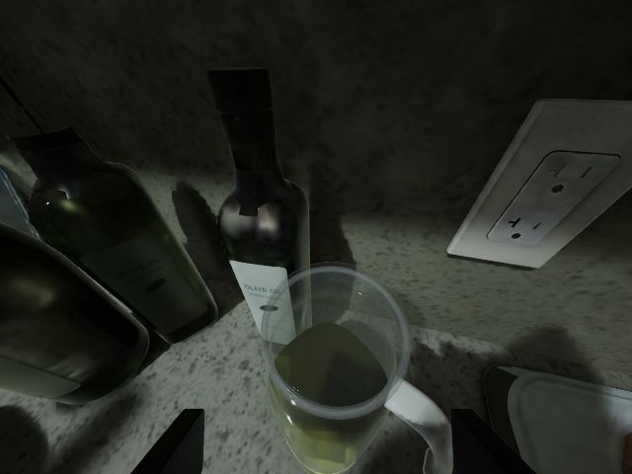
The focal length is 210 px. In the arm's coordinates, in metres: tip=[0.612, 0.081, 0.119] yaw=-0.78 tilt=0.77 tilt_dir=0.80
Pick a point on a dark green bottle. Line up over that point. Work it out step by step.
Dark green bottle: at (69, 182)
Going straight down, the gripper lands at: (322, 434)
Offset right in the picture ≈ -0.171 m
Offset up in the picture ≈ 0.113 m
Picture right, in the arm's axes = (cos(yaw), sin(yaw)) = (cos(-0.78), sin(-0.78)) = (0.711, -0.703)
Picture up, in the arm's axes = (-sin(yaw), cos(yaw)) = (0.703, 0.711)
Move = offset right · picture right + offset up · picture up = -0.171 · (0.711, -0.703) + 0.113 · (0.703, 0.711) = (-0.042, 0.201) m
New position = tip + move = (0.612, 0.081) + (-0.042, 0.201) = (0.570, 0.282) m
Length of the move = √((-0.042)² + 0.201²) = 0.205 m
Already lined up (within 0.02 m)? 0.205 ≥ 0.02, so no
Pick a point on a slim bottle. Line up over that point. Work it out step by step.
Slim bottle: at (267, 233)
Going straight down, the gripper lands at: (322, 434)
Offset right in the picture ≈ -0.031 m
Offset up in the picture ≈ 0.073 m
Picture right, in the arm's axes = (cos(yaw), sin(yaw)) = (cos(-0.78), sin(-0.78)) = (0.711, -0.703)
Picture up, in the arm's axes = (-sin(yaw), cos(yaw)) = (0.703, 0.711)
Move = offset right · picture right + offset up · picture up = -0.031 · (0.711, -0.703) + 0.073 · (0.703, 0.711) = (0.029, 0.074) m
New position = tip + move = (0.612, 0.081) + (0.029, 0.074) = (0.641, 0.155) m
Length of the move = √(0.029² + 0.074²) = 0.079 m
Already lined up (within 0.02 m)? 0.079 ≥ 0.02, so no
